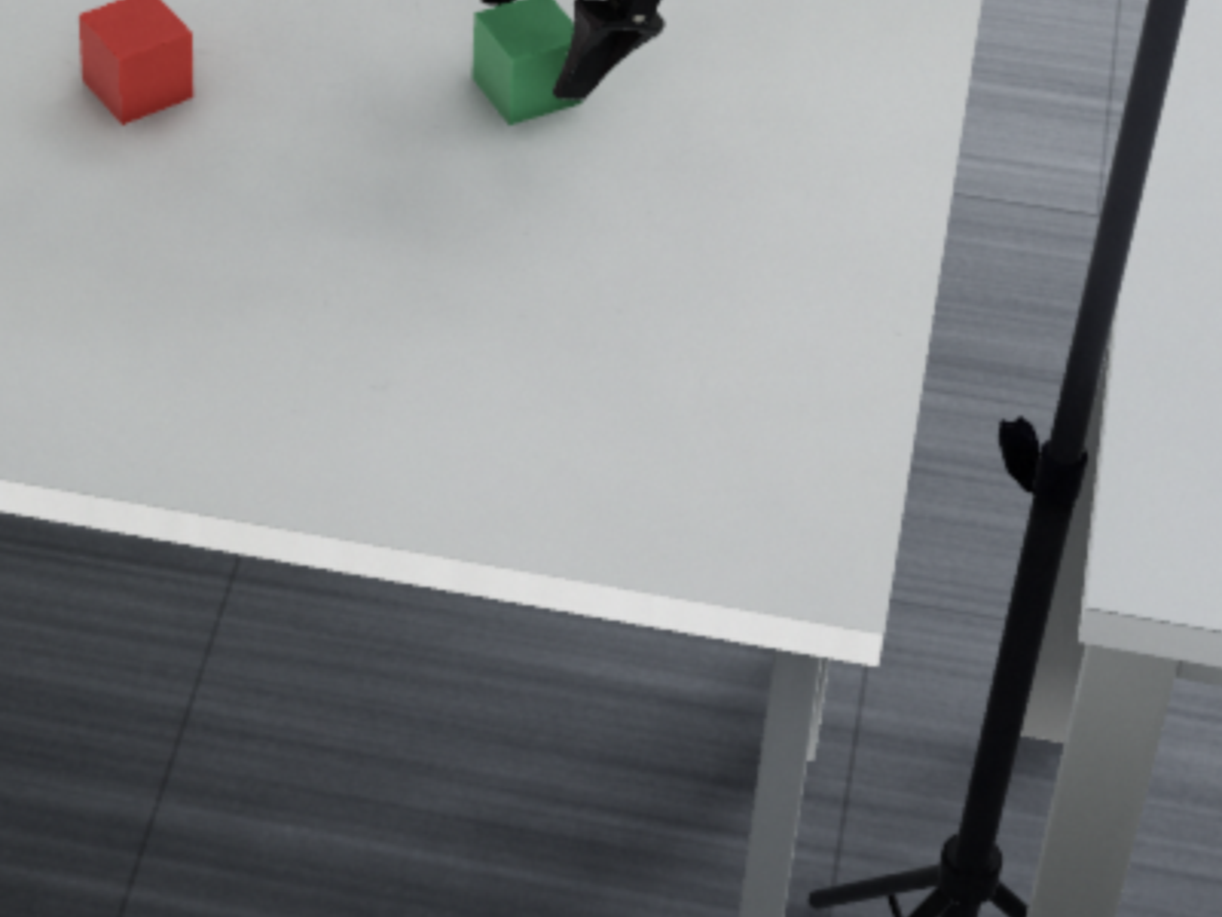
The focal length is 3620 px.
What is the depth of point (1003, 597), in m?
2.858
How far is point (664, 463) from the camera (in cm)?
194.2
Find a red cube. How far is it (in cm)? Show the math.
Pixel: (120, 47)
Opposite edges: (116, 0), (158, 112)
Span in the image = sqrt((158 - 116)**2 + (112 - 0)**2) = 120 px
Real span ~ 7.1 cm
Distance from the camera = focal length * real span / span in the image = 3620 * 7.1 / 120 = 214.2 cm
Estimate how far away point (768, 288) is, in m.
2.045
